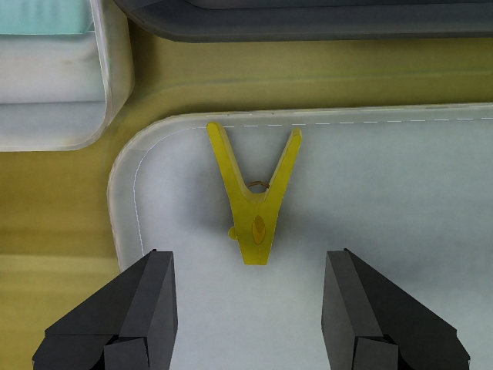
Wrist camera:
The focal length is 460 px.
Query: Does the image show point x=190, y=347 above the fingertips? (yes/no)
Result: No.
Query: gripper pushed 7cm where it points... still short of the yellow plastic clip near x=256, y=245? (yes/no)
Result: No.
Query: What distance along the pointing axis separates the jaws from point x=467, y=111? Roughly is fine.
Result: 3cm.
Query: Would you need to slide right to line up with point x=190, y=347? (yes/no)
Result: No.
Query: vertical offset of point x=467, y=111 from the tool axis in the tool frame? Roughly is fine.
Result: Up 5cm.
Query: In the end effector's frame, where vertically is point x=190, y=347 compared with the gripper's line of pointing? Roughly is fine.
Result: Down 7cm.
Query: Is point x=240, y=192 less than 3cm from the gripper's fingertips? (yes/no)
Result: No.
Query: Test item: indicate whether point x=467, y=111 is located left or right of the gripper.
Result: Right.
